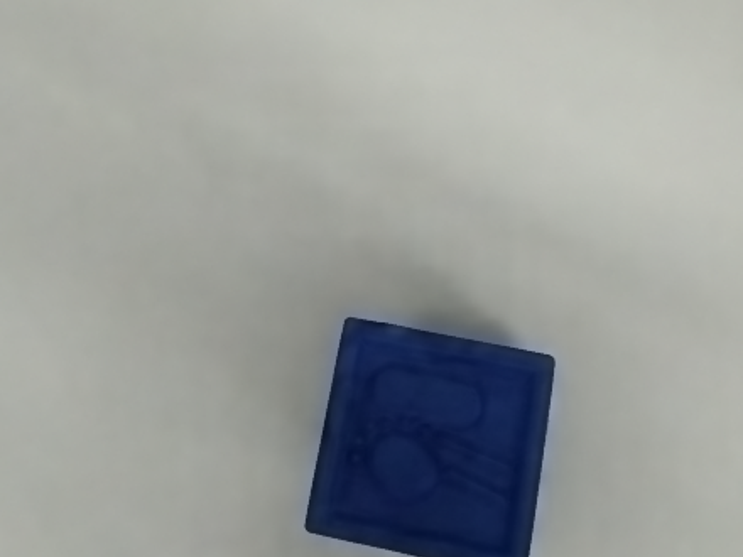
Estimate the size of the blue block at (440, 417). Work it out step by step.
Physical span ≈ 5.3 cm
Edge pixels: (413, 556), (456, 337)
Apparent span = √((456 − 413)² + (556 − 337)²) = 223 px
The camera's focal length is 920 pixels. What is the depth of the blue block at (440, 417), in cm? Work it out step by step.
Distance = focal length × physical span / apparent span = 920 × 5.3 / 223 = 21.9 cm
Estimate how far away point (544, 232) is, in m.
0.344
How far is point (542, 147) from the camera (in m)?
0.352
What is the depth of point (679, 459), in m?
0.320
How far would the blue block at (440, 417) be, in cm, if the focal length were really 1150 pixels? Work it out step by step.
Distance = focal length × physical span / apparent span = 1150 × 5.3 / 223 = 27.3 cm
